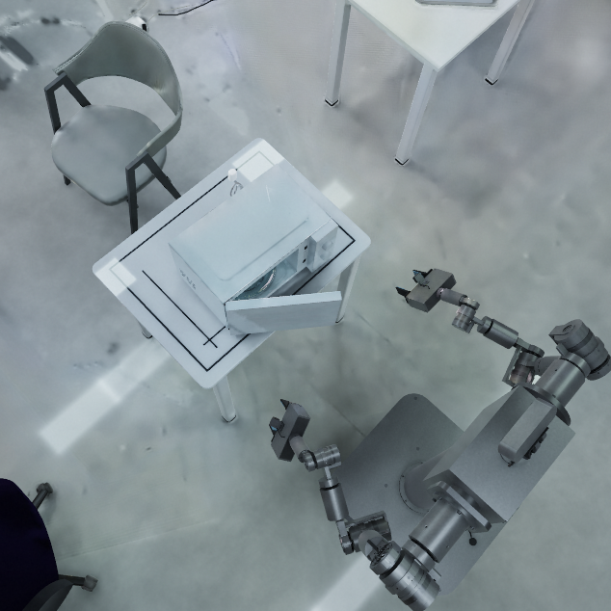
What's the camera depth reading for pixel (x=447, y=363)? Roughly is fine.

about 3.0 m

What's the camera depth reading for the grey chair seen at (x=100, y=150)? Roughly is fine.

about 2.8 m

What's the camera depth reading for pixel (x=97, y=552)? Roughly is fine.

about 2.7 m

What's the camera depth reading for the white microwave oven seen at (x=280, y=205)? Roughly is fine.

about 2.1 m

